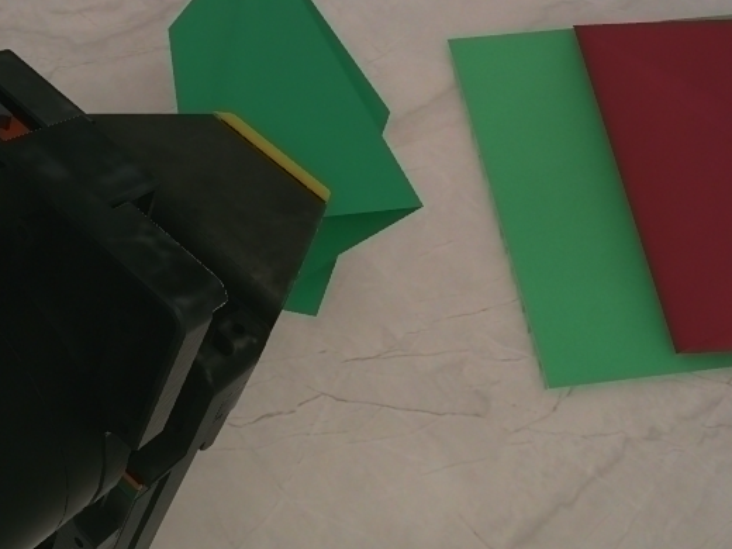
How far into the scene is the crimson paper plane at column 731, row 227, counting from the camera? Reply in plain English. Answer: It's roughly 30.3 centimeters from the lens.
I need the depth offset of the spot at column 282, row 476 relative to the spot at column 33, row 501, please. Reply in plain English. Answer: About 16.6 centimeters further away.
Which is farther out, the spot at column 99, row 104 or the spot at column 220, row 401? Reply in plain English. Answer: My answer is the spot at column 99, row 104.
Judging from the image, how far is the spot at column 33, row 501 from the crimson paper plane at column 731, row 227? Reply in plain English. Answer: About 26.0 centimeters, straight-line.
what depth is the spot at column 118, row 79 at
Reply in plain English. Answer: 39.2 centimeters or so.
